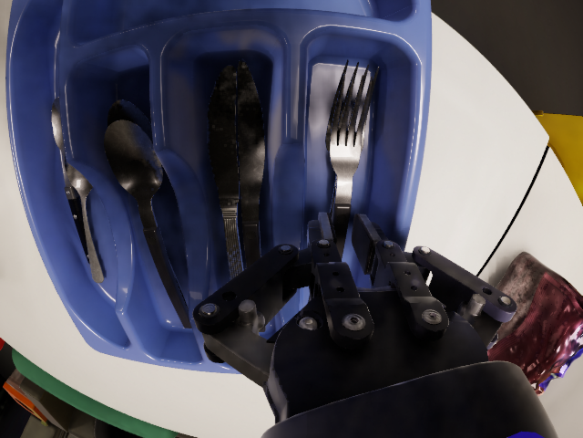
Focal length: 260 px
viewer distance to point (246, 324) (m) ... 0.08
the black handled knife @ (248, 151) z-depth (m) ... 0.16
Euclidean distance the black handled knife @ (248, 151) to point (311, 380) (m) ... 0.14
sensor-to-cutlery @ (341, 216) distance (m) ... 0.17
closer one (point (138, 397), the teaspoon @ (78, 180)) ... teaspoon @ (78, 180)
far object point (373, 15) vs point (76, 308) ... point (76, 308)
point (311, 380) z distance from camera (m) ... 0.06
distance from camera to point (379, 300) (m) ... 0.09
